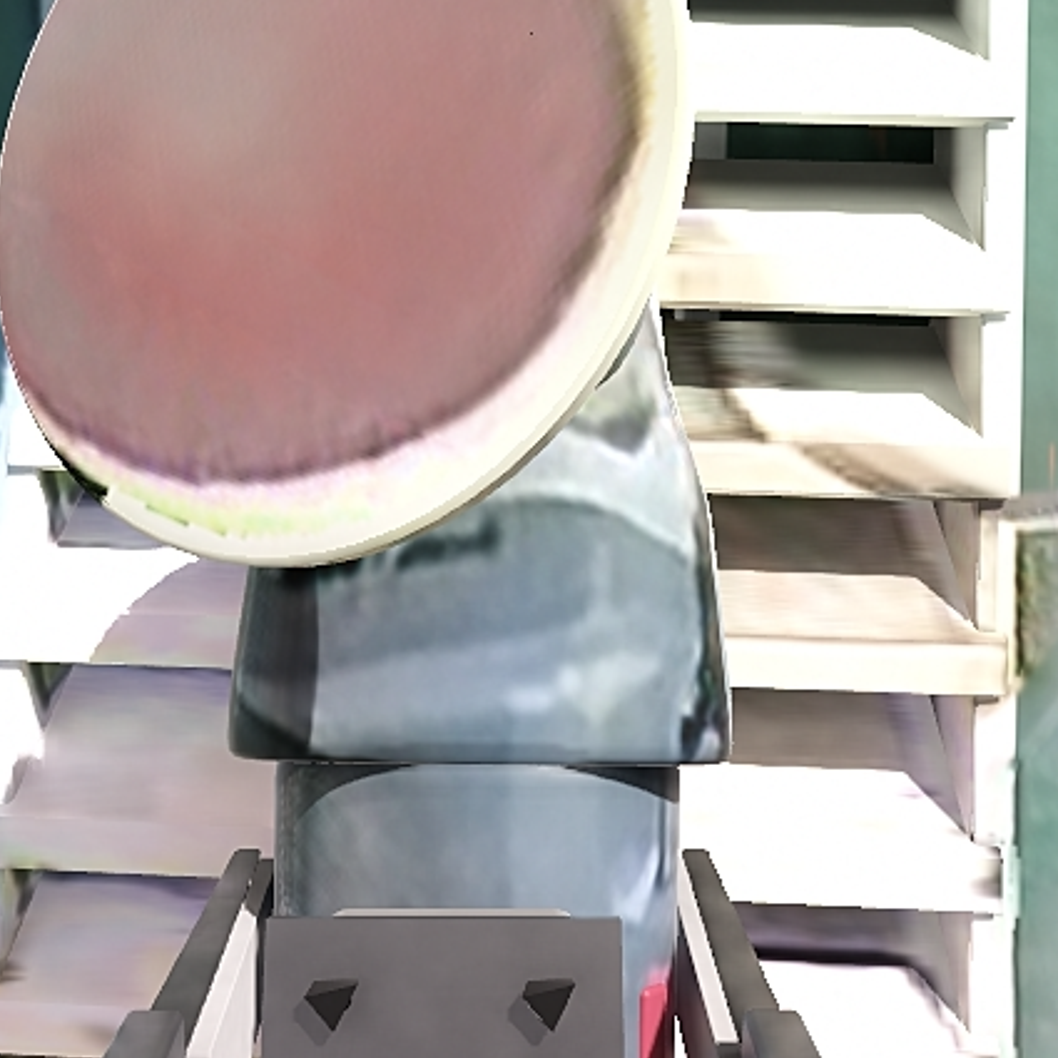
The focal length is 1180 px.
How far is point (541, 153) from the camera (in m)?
0.12
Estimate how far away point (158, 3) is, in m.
0.15
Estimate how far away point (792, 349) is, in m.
0.28
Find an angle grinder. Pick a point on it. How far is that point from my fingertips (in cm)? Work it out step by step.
Where the fingertips would meet: pixel (471, 903), depth ≈ 19.5 cm
Angle grinder: pixel (317, 23), depth ≈ 13.6 cm
Forward = object depth - fingertip depth = 13.6 - 19.5 = -5.9 cm
Right of the fingertips ≈ -1.7 cm
Down from the fingertips ≈ -12.3 cm
Straight-line distance = sqrt(forward^2 + right^2 + down^2) = sqrt((-5.9)^2 + (-1.7)^2 + (-12.3)^2) = 13.7 cm
